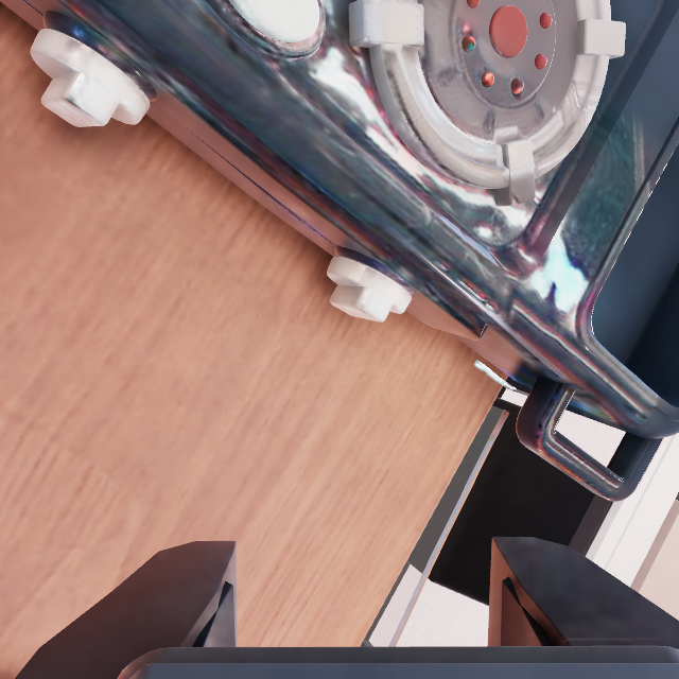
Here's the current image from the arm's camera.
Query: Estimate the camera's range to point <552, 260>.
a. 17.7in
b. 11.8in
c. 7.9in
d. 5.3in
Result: c
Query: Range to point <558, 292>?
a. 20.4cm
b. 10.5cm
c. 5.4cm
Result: a
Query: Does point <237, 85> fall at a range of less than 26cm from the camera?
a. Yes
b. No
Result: a
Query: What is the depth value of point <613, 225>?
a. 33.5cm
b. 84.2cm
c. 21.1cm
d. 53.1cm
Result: c
